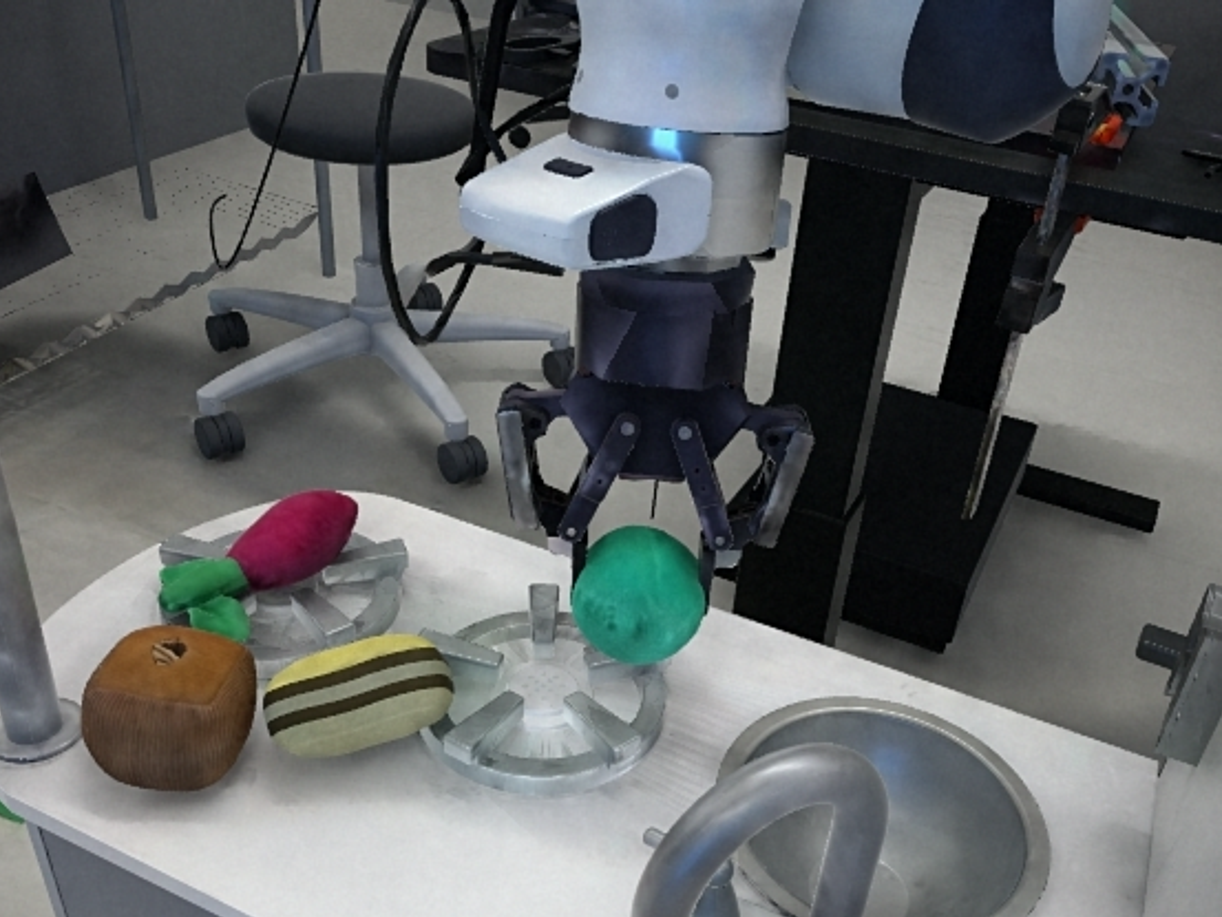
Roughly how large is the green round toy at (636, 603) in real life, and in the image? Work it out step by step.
Physical size ≈ 6.5 cm
Edges: (611, 658), (668, 535)
Size in the image = √((668 − 611)² + (658 − 535)²) = 136 px
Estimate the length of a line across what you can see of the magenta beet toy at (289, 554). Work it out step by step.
Physical size ≈ 10.3 cm
Edges: (190, 612), (357, 515)
Size in the image = √((357 − 190)² + (612 − 515)²) = 193 px
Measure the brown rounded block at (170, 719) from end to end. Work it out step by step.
Physical size ≈ 7.8 cm
Edges: (170, 625), (170, 790)
Size in the image = 790 − 625 = 165 px
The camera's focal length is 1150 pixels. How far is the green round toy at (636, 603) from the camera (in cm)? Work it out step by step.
Distance = focal length × physical size ÷ size in the image = 1150 × 6.5 ÷ 136 = 55.0 cm
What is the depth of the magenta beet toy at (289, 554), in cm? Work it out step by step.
Distance = focal length × physical size ÷ size in the image = 1150 × 10.3 ÷ 193 = 61.4 cm
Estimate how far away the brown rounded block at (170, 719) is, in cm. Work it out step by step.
Distance = focal length × physical size ÷ size in the image = 1150 × 7.8 ÷ 165 = 54.4 cm
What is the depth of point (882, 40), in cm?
44.5
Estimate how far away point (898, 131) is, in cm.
67.9
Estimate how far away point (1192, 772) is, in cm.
52.7
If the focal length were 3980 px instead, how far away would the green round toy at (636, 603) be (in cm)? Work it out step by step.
Distance = focal length × physical size ÷ size in the image = 3980 × 6.5 ÷ 136 = 190.2 cm
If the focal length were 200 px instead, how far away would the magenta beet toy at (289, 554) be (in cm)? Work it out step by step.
Distance = focal length × physical size ÷ size in the image = 200 × 10.3 ÷ 193 = 10.7 cm
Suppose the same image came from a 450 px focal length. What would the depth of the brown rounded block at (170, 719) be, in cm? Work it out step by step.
Distance = focal length × physical size ÷ size in the image = 450 × 7.8 ÷ 165 = 21.3 cm
